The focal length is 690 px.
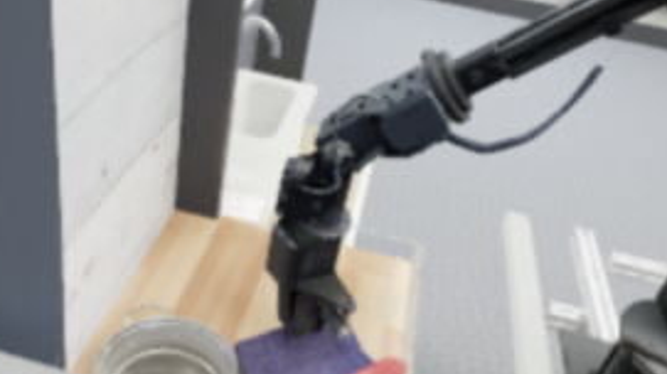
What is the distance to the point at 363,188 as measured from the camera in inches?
40.49

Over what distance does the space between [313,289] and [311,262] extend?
0.80 inches

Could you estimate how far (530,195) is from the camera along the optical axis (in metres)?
2.109

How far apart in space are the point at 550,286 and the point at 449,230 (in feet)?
0.957

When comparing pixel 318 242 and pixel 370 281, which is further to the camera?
pixel 370 281

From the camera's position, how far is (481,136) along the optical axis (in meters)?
2.394

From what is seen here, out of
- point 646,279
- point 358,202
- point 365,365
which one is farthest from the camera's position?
point 358,202

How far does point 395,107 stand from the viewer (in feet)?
1.316

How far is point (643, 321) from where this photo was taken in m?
0.524

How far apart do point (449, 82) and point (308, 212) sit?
12.6 centimetres

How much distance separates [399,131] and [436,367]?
1108 mm

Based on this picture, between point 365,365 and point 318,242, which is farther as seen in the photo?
point 365,365

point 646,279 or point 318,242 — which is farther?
point 646,279

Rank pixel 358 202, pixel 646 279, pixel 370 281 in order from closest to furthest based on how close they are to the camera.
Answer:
pixel 370 281
pixel 646 279
pixel 358 202

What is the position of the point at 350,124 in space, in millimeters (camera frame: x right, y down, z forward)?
(10, -38, 427)

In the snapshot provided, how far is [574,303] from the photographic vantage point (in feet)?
5.569

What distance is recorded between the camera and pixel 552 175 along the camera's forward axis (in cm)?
224.4

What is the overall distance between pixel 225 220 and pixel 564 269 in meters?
1.332

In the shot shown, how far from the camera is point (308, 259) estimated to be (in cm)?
47.9

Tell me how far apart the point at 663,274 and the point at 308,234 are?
52.1 cm

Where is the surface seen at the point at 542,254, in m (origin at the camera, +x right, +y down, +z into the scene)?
(0.548, 0.181, 1.852)

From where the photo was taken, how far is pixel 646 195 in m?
2.246

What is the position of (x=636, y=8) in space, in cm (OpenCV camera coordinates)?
(15.8, -9.3, 38.0)
